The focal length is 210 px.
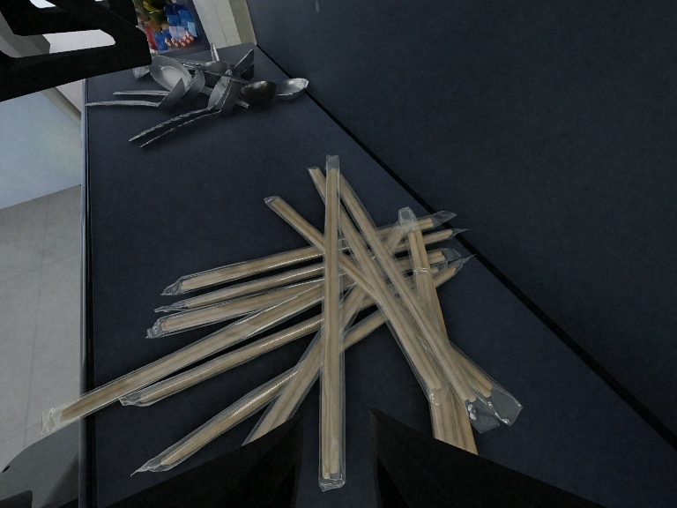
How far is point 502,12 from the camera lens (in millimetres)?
113

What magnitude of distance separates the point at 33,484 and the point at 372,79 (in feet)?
3.15

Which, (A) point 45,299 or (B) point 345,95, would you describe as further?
(A) point 45,299

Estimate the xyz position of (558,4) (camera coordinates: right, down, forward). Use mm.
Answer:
(101, -115, 97)

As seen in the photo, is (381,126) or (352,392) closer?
(352,392)

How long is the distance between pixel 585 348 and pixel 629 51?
0.18 meters

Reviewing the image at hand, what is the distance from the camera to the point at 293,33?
30.6 cm

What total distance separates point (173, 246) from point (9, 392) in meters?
1.48

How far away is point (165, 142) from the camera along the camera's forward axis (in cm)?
27.1

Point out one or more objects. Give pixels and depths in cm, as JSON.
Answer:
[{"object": "piled silver spoon", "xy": [219, 88], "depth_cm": 31.1}]

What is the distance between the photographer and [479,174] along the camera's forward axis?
16.4cm

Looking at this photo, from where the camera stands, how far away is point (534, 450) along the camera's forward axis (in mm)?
125

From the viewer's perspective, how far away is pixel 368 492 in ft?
0.38

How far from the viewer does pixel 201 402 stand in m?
0.14

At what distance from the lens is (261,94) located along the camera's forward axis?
28.6 centimetres

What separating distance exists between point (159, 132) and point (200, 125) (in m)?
0.05

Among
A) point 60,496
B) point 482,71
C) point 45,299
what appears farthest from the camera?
point 45,299

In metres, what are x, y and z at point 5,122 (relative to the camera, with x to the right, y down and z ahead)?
(-1.582, -0.627, 0.998)
